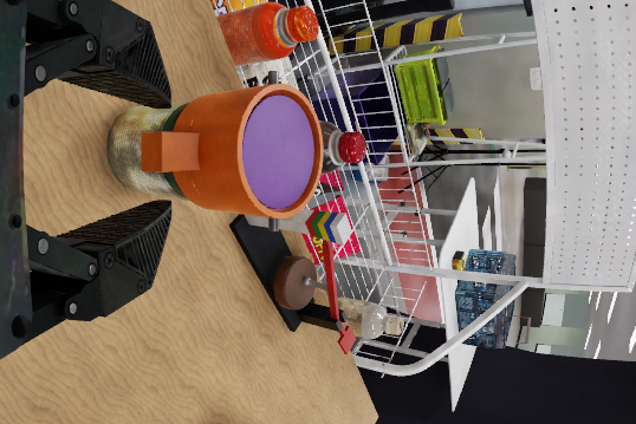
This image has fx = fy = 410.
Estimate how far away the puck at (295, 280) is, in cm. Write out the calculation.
True size ≈ 6.0 cm
Edge pixels: (288, 309), (301, 256)
Size in pixels = √((301 - 288)² + (309 - 256)²) = 55 px
Distance = focal length × true size / size in pixels = 410 × 6.0 / 55 = 44.7 cm
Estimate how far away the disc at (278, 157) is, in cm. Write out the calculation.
True size ≈ 6.2 cm
Edge pixels: (278, 94), (278, 208)
Size in pixels = 208 - 94 = 114 px
Distance = focal length × true size / size in pixels = 410 × 6.2 / 114 = 22.3 cm
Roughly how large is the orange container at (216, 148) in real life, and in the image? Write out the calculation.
True size ≈ 9.1 cm
Edge pixels: (186, 197), (315, 113)
Size in pixels = √((315 - 186)² + (197 - 113)²) = 154 px
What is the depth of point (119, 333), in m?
0.297
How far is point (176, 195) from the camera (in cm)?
25.7
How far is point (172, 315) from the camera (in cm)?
34.2
